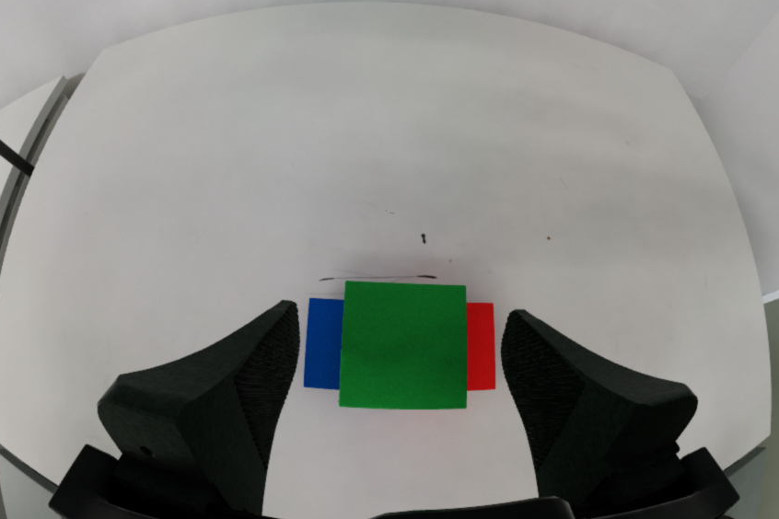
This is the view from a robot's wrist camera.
Question: Exceeds 0.09 meters in width: the green cube at (397,330)?
Answer: Nope.

